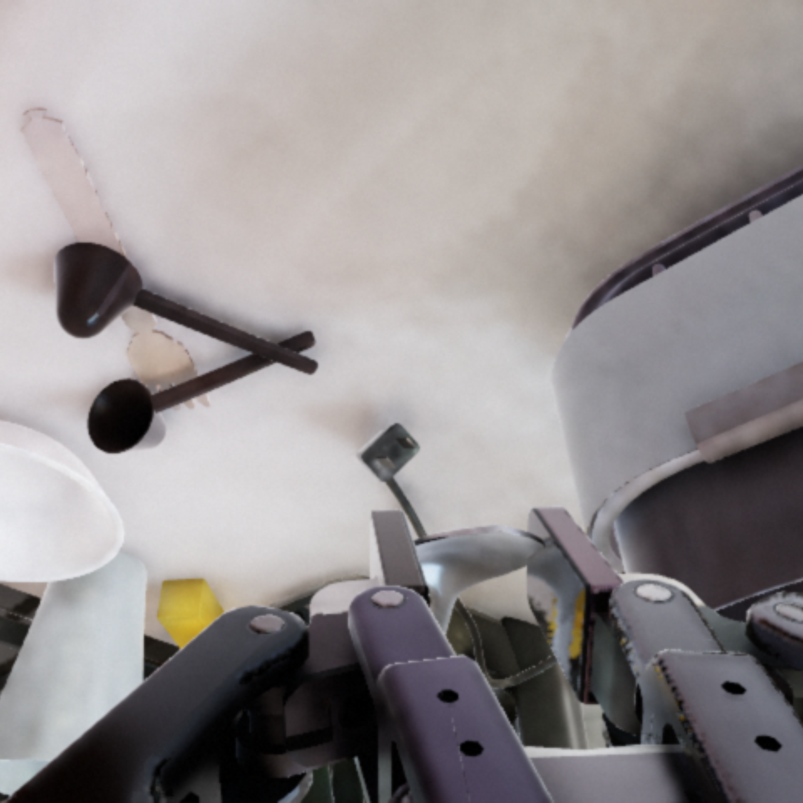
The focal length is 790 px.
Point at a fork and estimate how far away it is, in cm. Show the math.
Location: (57, 146)
Edges: (32, 109), (103, 245)
Size in pixels = sqrt((103 - 32)^2 + (245 - 109)^2) = 153 px
Real size ≈ 5.6 cm
Depth = focal length * real size / size in pixels = 790 * 5.6 / 153 = 28.9 cm
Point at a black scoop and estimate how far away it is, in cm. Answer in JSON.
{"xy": [81, 276], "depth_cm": 29.7}
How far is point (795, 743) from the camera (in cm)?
8.0
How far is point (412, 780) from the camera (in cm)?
8.2
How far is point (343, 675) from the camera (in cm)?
11.0
